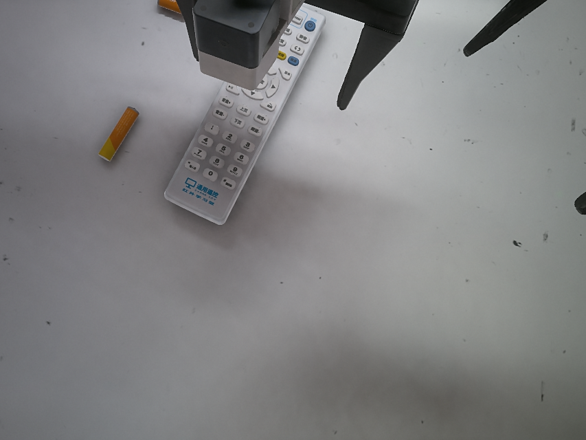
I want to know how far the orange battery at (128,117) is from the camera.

About 19.0 inches.

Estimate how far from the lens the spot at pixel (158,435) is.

The spot at pixel (158,435) sits about 18.0 inches away.

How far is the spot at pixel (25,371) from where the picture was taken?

Close to 17.9 inches.

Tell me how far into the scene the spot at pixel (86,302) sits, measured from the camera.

Maybe 18.4 inches.

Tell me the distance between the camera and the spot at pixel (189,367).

It's about 18.4 inches away.

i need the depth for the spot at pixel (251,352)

18.6 inches, roughly.

